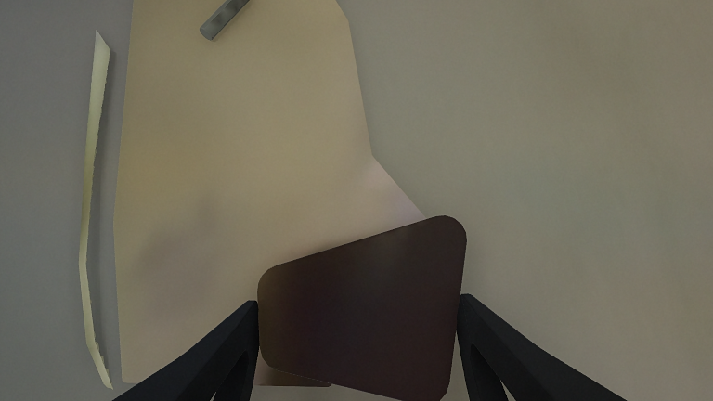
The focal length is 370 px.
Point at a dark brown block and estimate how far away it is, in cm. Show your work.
Position in the image: (356, 294)
Endpoints: (257, 287), (457, 312)
Apparent span = √((457 - 257)² + (312 - 287)²) = 202 px
True span ≈ 6.5 cm
Distance from the camera = focal length × true span / apparent span = 370 × 6.5 / 202 = 11.9 cm
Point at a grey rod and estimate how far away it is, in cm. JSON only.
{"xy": [214, 28], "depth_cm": 19.3}
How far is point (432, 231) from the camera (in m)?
0.13
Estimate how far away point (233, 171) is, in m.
0.17
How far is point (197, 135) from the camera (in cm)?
17.6
